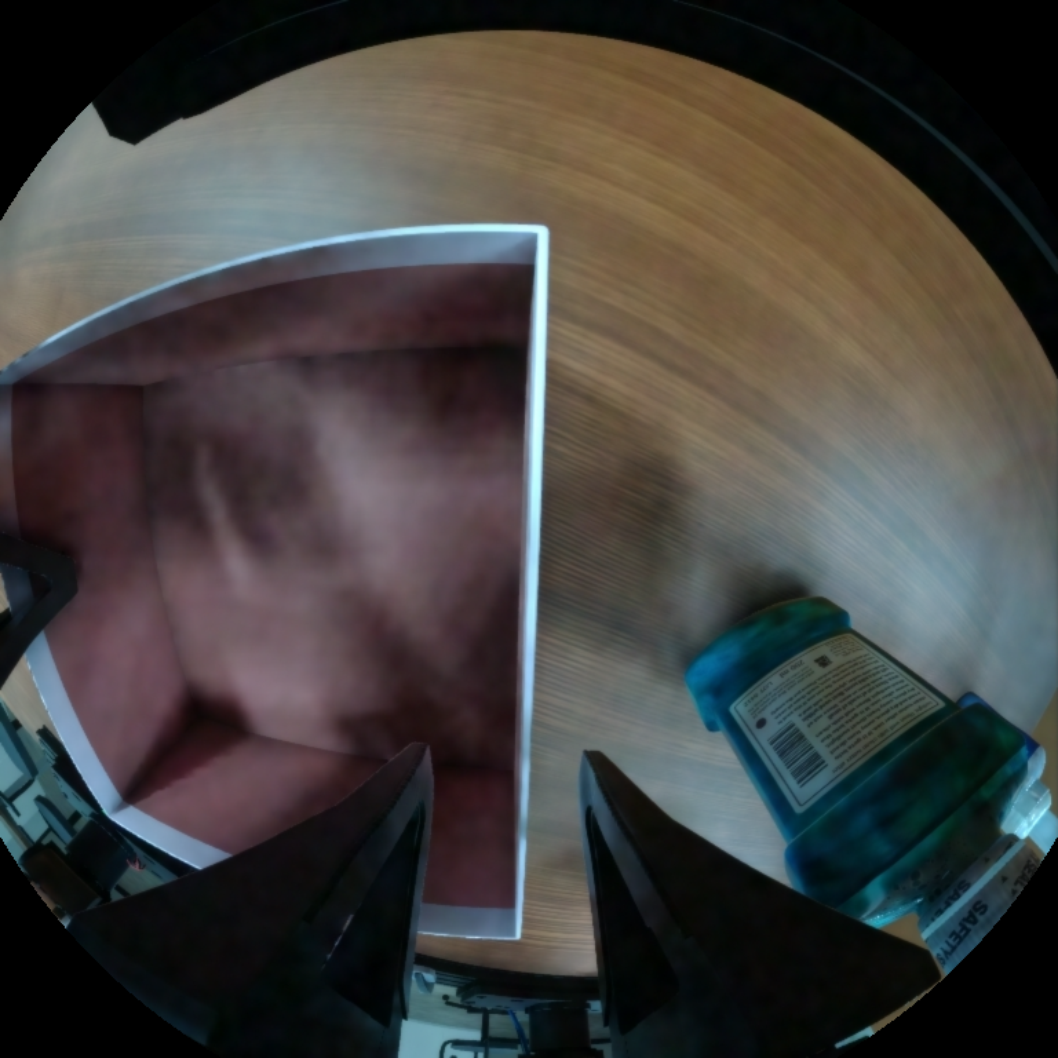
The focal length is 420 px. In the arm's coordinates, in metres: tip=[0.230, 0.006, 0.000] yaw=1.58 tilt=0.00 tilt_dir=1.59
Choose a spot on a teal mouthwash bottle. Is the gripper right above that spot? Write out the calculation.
Teal mouthwash bottle: at (823, 733)
Where the gripper would land: (518, 658)
Error right in the image: about 0.090 m
Error up in the image: about -0.005 m
Image right, in the arm's axes = (cos(yaw), sin(yaw)) = (cos(1.58), sin(1.58)) = (-0.009, 1.000)
Image up, in the arm's axes = (-sin(yaw), cos(yaw)) = (-1.000, -0.009)
Move = error right * image right + error up * image up = 0.090 * (-0.009, 1.000) + (-0.005) * (-1.000, -0.009) = (0.004, 0.090) m
Goal = tip + move = (0.230, 0.006) + (0.004, 0.090) = (0.234, 0.096) m
Length of the move = sqrt(0.004^2 + 0.090^2) = 0.090 m
Lined up (within 0.02 m)? 0.090 >= 0.02, so no
